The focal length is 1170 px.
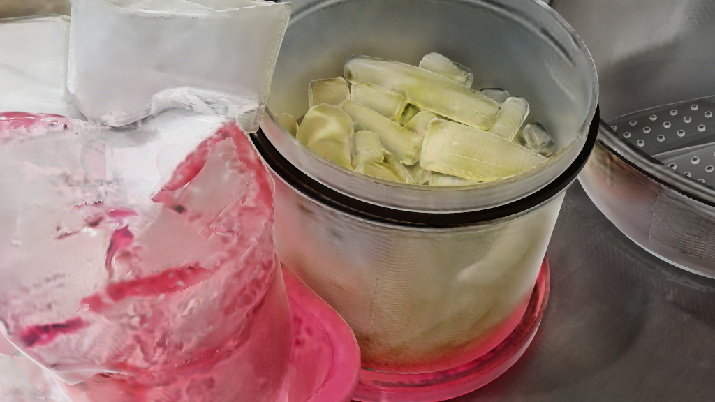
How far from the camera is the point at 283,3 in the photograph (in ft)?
1.208

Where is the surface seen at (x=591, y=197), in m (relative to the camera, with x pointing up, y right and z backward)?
(0.001, 0.099, -0.494)

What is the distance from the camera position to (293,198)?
396 millimetres

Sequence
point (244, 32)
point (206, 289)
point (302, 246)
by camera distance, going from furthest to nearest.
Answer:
point (302, 246) → point (244, 32) → point (206, 289)

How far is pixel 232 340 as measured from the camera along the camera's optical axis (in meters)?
0.343

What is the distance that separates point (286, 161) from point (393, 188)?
0.131 ft

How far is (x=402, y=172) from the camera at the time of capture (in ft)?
1.408

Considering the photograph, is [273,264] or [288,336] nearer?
[273,264]

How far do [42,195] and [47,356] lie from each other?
0.048 m

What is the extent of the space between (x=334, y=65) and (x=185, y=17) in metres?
0.116

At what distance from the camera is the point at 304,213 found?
0.396 metres

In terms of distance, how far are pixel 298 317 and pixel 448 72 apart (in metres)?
0.118

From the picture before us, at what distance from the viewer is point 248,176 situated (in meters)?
0.344

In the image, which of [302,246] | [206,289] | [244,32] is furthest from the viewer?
[302,246]

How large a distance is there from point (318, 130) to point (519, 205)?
0.271ft

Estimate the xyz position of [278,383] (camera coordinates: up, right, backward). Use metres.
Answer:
(-0.058, -0.025, -0.374)

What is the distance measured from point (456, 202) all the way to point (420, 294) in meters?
0.049

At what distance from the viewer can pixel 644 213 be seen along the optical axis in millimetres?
454

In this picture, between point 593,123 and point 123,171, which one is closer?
point 123,171

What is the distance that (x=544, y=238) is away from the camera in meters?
0.422

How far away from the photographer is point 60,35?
1.229 feet

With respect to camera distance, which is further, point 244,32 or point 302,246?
point 302,246

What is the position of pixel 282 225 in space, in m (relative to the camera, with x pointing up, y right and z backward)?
(-0.009, -0.027, -0.414)
